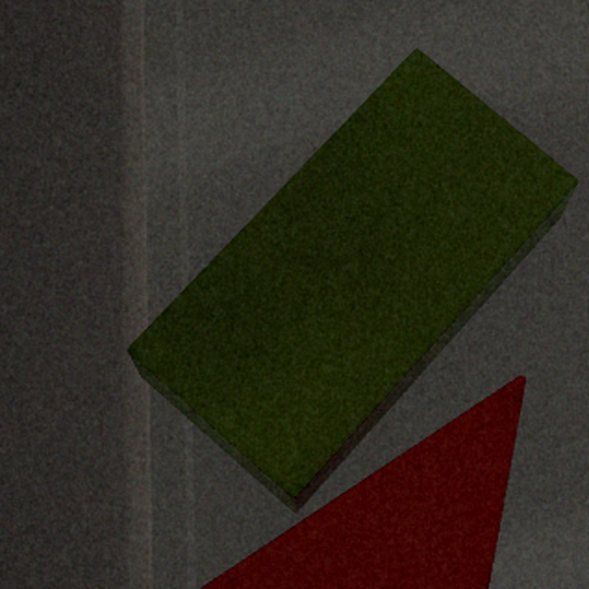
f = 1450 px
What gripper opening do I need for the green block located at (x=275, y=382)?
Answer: 2.6 cm
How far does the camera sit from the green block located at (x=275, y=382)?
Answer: 16.3 cm
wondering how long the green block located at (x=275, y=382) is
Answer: 5.1 cm
